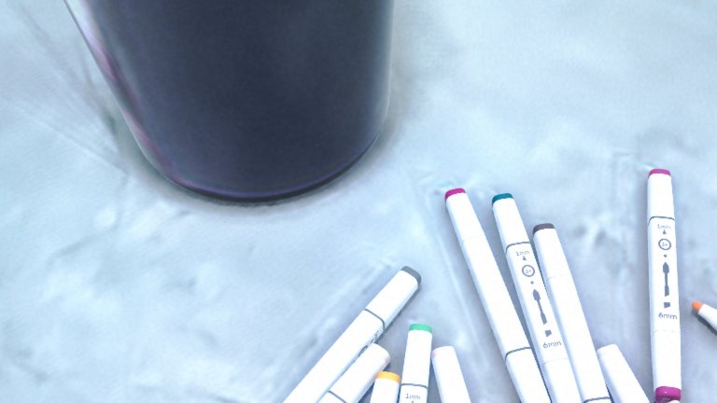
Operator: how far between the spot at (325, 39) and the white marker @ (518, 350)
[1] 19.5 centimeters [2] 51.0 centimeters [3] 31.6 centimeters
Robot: 1
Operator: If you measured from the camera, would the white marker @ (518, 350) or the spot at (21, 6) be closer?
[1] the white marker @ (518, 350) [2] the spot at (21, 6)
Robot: 1
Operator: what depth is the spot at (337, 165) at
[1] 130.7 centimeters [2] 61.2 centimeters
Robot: 2
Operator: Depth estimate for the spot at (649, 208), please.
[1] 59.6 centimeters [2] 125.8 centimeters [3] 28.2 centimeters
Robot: 1
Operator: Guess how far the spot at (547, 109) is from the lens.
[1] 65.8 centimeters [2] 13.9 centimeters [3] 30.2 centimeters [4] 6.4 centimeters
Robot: 1
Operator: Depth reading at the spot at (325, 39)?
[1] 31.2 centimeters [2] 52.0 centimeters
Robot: 2
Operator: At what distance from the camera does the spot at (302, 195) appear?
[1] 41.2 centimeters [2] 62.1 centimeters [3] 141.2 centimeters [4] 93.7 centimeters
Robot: 2
